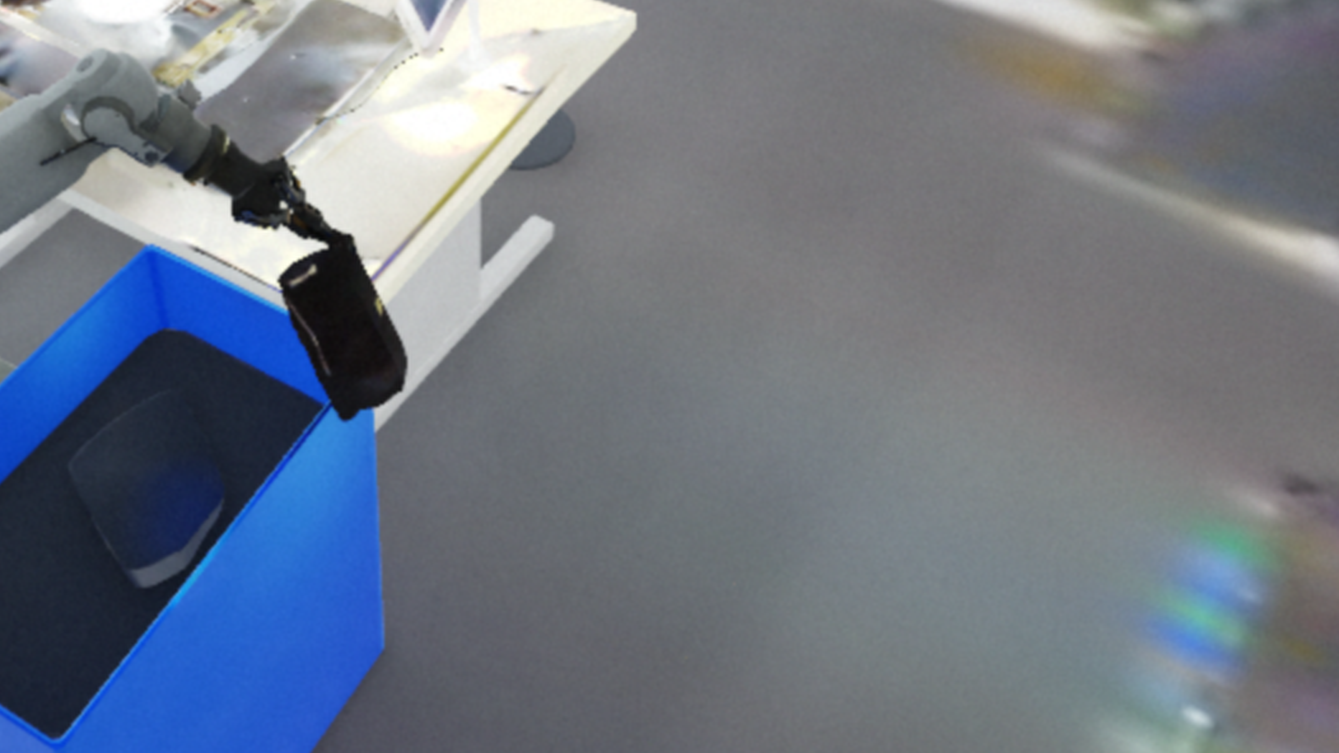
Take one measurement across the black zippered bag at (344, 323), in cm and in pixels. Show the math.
Real size ≈ 11.5 cm
Edge pixels: (303, 343), (383, 305)
Size in the image = √((383 − 303)² + (343 − 305)²) = 89 px
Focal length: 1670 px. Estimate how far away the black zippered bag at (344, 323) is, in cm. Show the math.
Depth = focal length × real size / size in the image = 1670 × 11.5 / 89 = 215.8 cm
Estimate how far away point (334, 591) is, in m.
2.511
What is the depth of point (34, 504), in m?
2.263
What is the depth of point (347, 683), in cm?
272.6
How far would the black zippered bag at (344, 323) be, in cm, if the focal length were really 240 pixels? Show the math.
Depth = focal length × real size / size in the image = 240 × 11.5 / 89 = 31.0 cm
